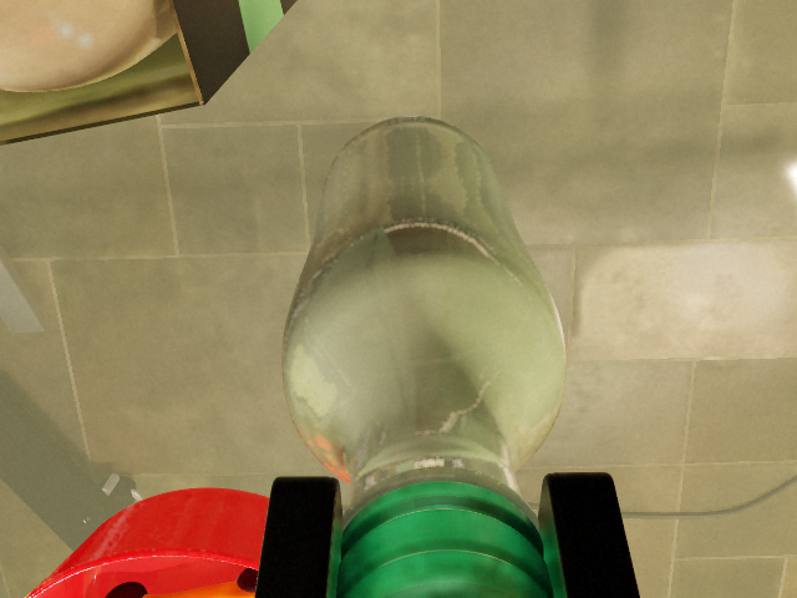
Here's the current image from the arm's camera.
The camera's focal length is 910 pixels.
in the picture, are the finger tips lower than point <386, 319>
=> yes
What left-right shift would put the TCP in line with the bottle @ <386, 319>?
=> 0.3 inches to the left
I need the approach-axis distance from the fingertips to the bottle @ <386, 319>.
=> 1.4 inches
